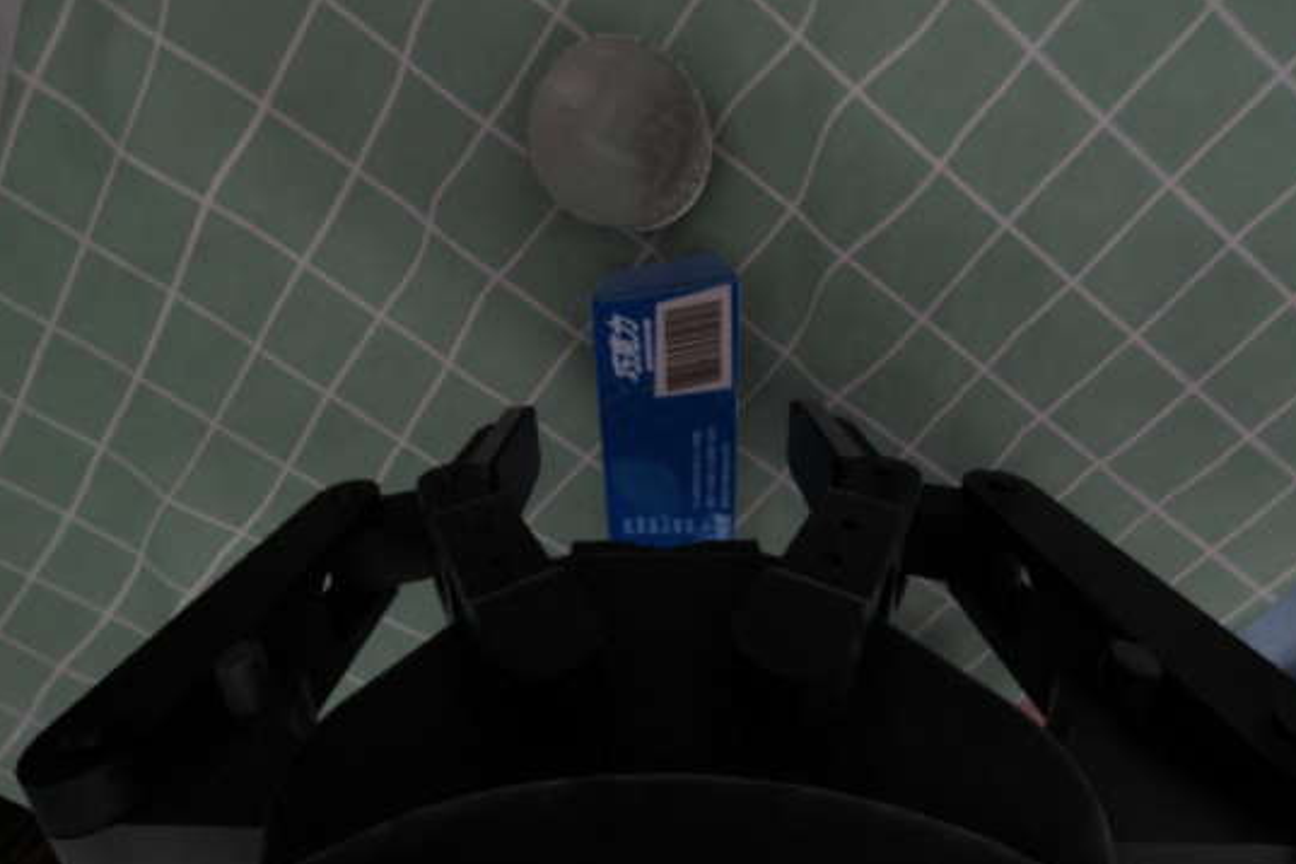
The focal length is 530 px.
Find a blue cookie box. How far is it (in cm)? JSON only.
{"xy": [643, 411], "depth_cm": 18.4}
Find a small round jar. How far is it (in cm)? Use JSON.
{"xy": [633, 162], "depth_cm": 18.1}
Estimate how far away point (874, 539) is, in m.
0.075
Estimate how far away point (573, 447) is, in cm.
25.6
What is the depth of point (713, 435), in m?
0.186
